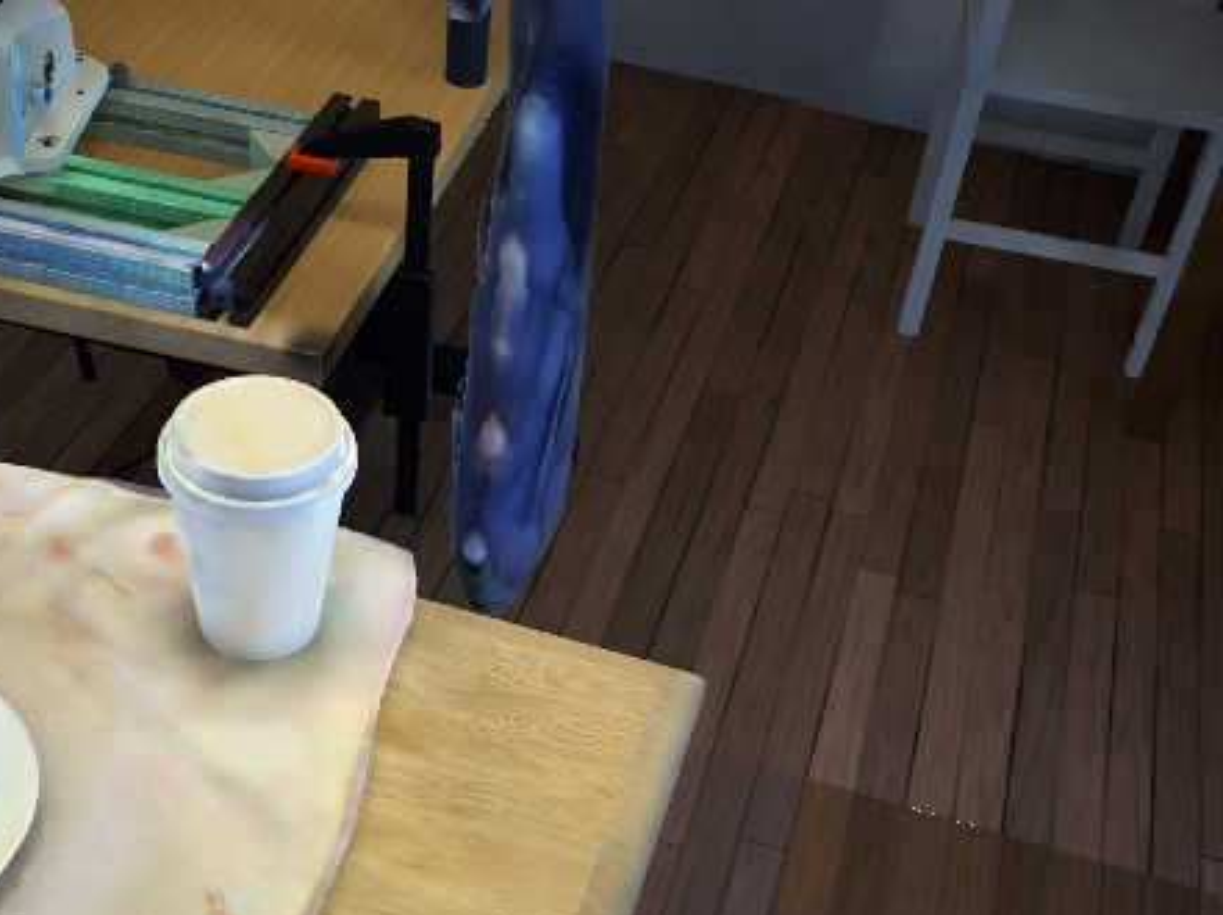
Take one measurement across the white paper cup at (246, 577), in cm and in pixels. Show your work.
Real size ≈ 6.4 cm
Edges: (189, 578), (327, 576)
Size in pixels = sqrt((327 - 189)^2 + (578 - 576)^2) = 138 px
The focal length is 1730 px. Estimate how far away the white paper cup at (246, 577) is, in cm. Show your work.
Distance = focal length * real size / size in pixels = 1730 * 6.4 / 138 = 80.2 cm
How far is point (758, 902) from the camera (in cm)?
189.0
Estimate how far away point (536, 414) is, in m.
1.016
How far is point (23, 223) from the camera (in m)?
1.135
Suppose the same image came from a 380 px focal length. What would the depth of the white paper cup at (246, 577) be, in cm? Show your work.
Distance = focal length * real size / size in pixels = 380 * 6.4 / 138 = 17.6 cm
